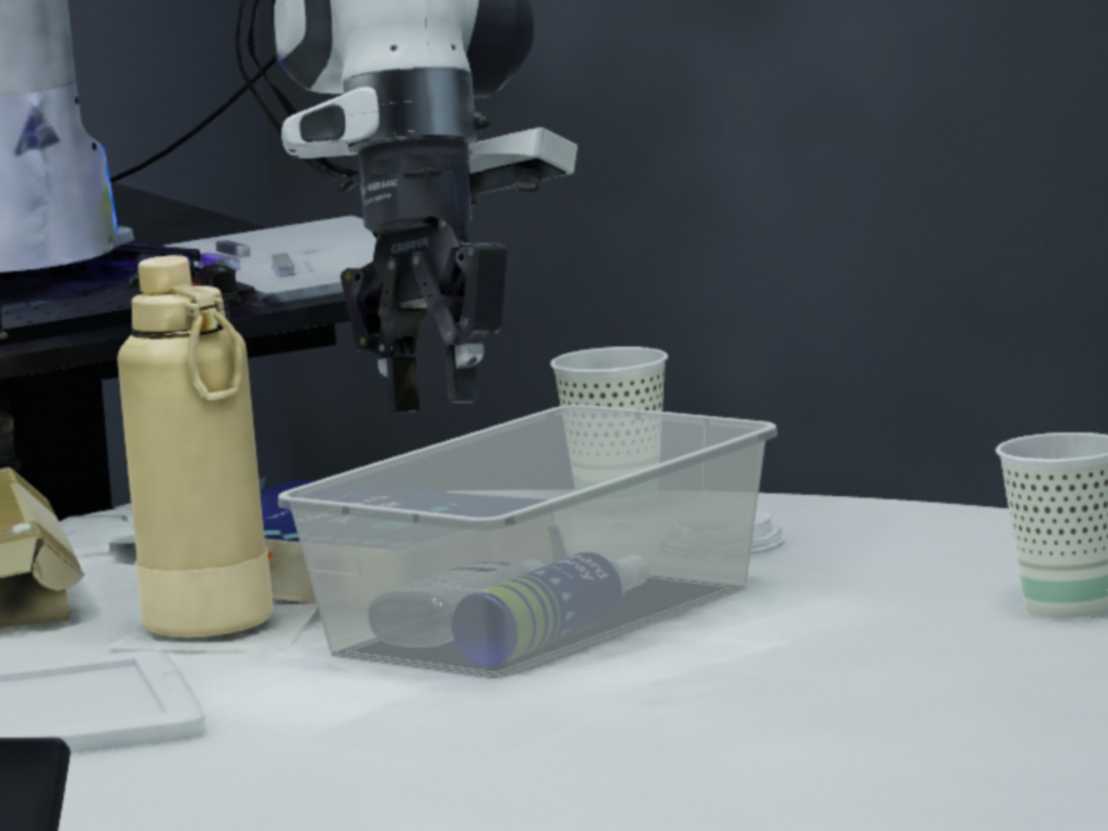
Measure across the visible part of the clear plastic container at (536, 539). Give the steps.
Physical size ≈ 33.6 cm
Edge pixels: (318, 607), (761, 470)
Size in the image = sqrt((761 - 318)^2 + (607 - 470)^2) = 464 px
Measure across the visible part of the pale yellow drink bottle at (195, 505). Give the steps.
Physical size ≈ 21.4 cm
Edge pixels: (178, 330), (209, 635)
Size in the image = sqrt((209 - 178)^2 + (635 - 330)^2) = 307 px
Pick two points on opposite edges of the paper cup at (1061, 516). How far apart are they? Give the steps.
Physical size ≈ 13.3 cm
Edge pixels: (1061, 432), (1061, 617)
Size in the image = 617 - 432 = 185 px
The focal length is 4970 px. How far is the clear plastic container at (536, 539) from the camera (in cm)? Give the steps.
Distance = focal length * physical size / size in the image = 4970 * 33.6 / 464 = 359.9 cm
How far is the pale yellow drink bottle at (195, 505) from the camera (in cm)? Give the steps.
Distance = focal length * physical size / size in the image = 4970 * 21.4 / 307 = 346.4 cm
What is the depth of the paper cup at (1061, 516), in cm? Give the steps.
Distance = focal length * physical size / size in the image = 4970 * 13.3 / 185 = 357.3 cm
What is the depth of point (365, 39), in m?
3.341
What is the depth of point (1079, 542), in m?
3.348
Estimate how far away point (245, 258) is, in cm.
413.1
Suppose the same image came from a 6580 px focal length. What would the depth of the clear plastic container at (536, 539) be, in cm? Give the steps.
Distance = focal length * physical size / size in the image = 6580 * 33.6 / 464 = 476.5 cm
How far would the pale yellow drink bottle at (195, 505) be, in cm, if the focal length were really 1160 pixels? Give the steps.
Distance = focal length * physical size / size in the image = 1160 * 21.4 / 307 = 80.9 cm
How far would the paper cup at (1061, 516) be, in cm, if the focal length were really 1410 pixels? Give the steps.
Distance = focal length * physical size / size in the image = 1410 * 13.3 / 185 = 101.4 cm
